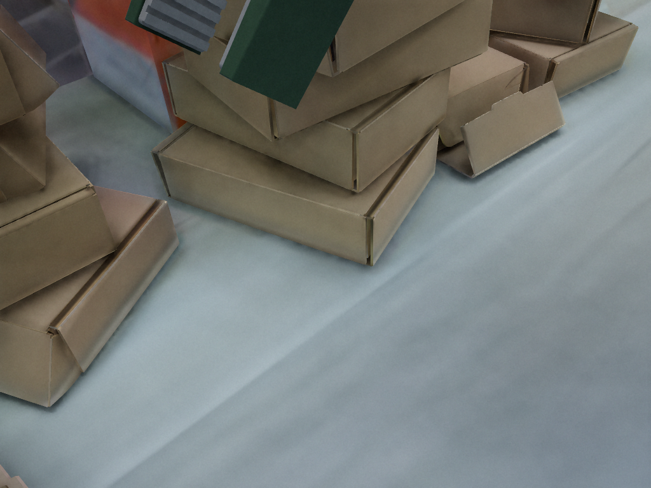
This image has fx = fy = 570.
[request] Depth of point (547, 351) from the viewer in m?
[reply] 0.284 metres
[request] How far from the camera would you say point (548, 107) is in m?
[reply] 0.407 metres
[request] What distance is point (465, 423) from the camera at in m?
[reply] 0.258 metres
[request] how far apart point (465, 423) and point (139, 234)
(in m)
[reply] 0.190 metres
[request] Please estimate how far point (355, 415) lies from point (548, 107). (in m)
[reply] 0.269 metres
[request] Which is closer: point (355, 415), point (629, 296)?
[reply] point (355, 415)
